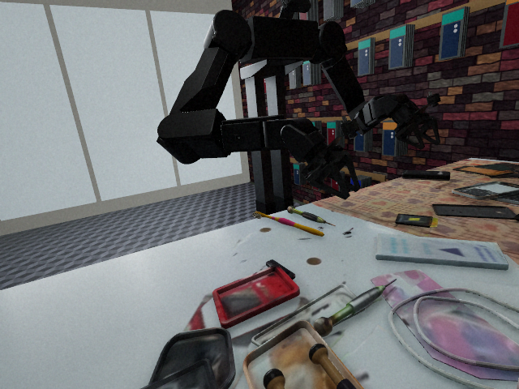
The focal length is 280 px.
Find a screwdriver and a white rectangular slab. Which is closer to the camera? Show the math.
Screwdriver: pixel (277, 379), depth: about 23.5 cm
White rectangular slab: pixel (494, 254), depth: about 40.1 cm
Comparison: 23.5 < 40.1
Closer: screwdriver
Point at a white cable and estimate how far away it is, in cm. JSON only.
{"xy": [424, 361], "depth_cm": 25.7}
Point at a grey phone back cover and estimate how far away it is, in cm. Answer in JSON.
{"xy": [452, 210], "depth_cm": 58.6}
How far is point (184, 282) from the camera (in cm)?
42.6
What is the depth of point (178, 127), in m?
0.69
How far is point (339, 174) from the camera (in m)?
0.56
